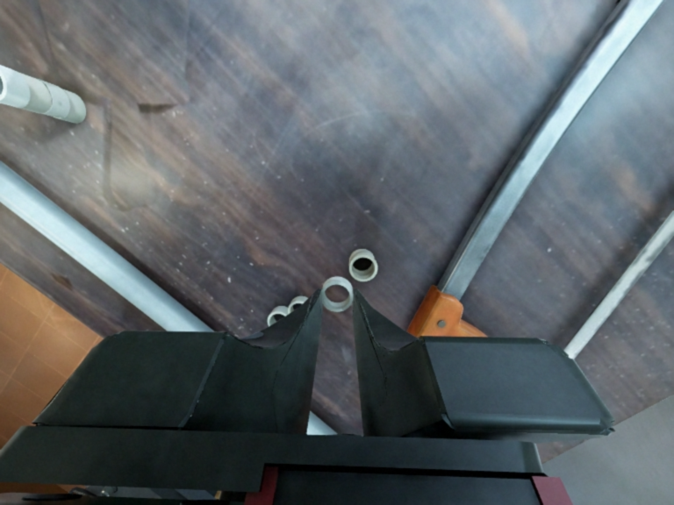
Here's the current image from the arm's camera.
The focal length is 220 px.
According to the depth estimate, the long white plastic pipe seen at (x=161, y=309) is 19 cm from the camera.
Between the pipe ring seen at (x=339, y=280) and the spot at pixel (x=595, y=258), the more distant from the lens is the spot at pixel (x=595, y=258).
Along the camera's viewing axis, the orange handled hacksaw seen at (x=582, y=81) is 13 cm out.
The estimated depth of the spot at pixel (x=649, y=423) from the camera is 40 cm.
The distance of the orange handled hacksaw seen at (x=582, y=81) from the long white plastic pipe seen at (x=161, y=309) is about 34 cm.
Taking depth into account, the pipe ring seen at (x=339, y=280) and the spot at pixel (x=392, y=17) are 17 cm apart.
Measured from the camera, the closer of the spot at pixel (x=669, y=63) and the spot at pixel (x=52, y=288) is the spot at pixel (x=669, y=63).
